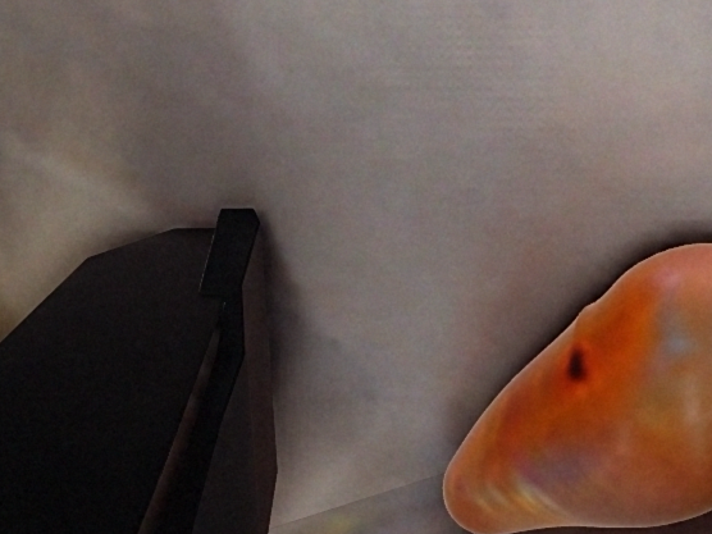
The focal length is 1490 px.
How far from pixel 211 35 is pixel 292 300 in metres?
0.025

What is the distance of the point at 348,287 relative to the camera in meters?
0.118

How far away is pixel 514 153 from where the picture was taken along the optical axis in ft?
0.360

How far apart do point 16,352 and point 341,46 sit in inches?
1.19

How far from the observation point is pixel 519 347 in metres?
0.122

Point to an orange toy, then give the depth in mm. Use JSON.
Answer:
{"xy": [564, 441], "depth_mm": 108}

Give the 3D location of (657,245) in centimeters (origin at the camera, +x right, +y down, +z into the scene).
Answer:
(2.4, -0.2, 11.5)

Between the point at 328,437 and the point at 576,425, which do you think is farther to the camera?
the point at 328,437

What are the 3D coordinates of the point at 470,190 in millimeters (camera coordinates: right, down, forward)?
(9, -6, 112)

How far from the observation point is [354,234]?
4.53 inches

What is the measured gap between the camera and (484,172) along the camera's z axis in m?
0.111

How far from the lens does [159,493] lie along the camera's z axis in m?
0.083

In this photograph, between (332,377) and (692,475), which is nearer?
(692,475)

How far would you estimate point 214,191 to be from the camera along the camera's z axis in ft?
0.369

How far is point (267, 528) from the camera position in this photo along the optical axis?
0.387 ft

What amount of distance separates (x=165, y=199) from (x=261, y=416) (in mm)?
18
